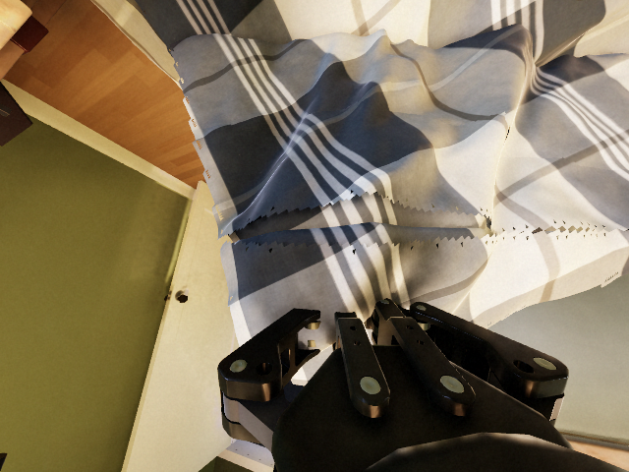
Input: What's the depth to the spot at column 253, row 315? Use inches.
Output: Approximately 5 inches.
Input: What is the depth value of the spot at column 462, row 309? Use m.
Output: Looks like 0.17 metres.
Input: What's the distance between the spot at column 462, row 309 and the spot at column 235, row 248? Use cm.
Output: That's roughly 18 centimetres.
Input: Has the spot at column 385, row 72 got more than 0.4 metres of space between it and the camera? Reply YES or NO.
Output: NO.
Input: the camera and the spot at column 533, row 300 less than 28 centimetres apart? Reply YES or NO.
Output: YES.
